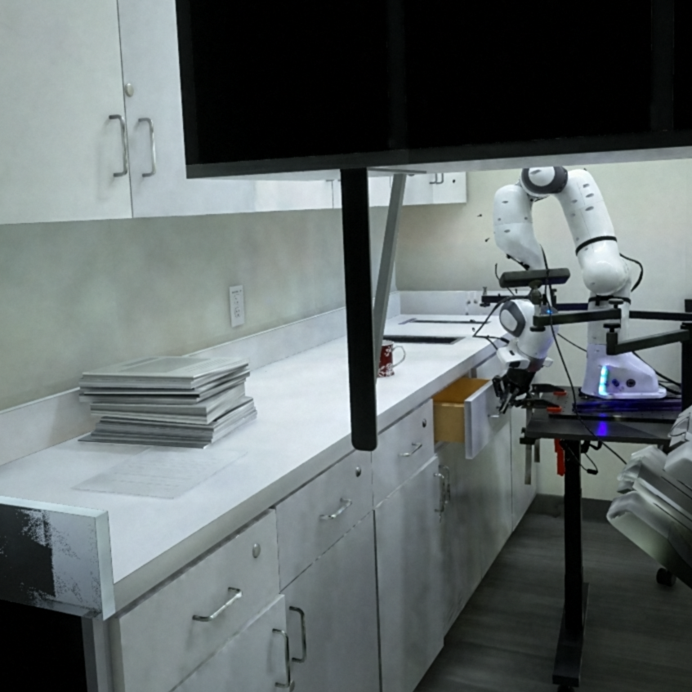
the depth at the stacked reading material at (171, 413) (meters)? Digits only.

1.77

Answer this for the image: the spot at pixel (575, 595) closer to the camera than the door at (497, 481)?

Yes.

So how far is the door at (497, 481) from the stacked reading material at (171, 413) (meters)? Digits only.

1.59

At what distance from the camera does the spot at pixel (4, 679) appear (meters)? Digits only.

1.24

